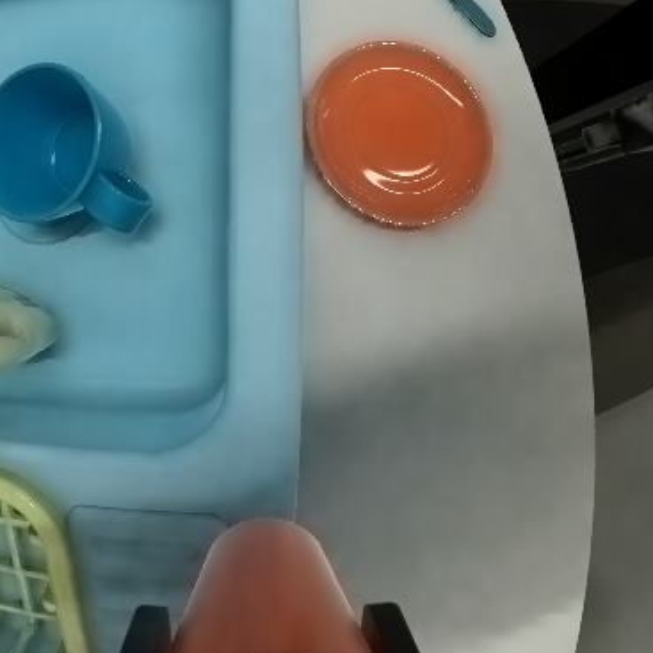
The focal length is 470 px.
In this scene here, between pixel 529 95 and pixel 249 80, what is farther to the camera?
pixel 529 95

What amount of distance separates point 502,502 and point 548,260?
0.479 feet

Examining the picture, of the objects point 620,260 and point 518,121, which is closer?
point 518,121

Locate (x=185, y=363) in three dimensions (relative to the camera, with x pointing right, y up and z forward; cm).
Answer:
(-5.7, -1.6, 18.6)

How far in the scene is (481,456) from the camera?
0.259 metres

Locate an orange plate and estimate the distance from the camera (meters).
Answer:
(401, 169), 0.228 meters

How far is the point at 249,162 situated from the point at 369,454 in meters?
0.173

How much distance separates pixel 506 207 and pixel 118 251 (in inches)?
7.86

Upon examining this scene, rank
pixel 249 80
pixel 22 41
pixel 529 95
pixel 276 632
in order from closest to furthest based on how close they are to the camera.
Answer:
1. pixel 276 632
2. pixel 249 80
3. pixel 22 41
4. pixel 529 95

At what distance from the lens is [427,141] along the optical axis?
228 mm

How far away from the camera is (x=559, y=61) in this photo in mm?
417

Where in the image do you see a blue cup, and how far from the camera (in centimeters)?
(56, 128), 16.5 centimeters

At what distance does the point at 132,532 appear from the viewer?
13.1 cm

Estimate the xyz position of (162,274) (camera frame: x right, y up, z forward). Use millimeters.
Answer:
(-66, 21, 181)

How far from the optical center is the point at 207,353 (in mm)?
187

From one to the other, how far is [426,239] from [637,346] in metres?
1.103

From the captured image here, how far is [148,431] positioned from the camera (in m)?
0.153

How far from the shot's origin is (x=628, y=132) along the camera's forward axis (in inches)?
8.26

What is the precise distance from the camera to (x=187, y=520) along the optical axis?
133 millimetres
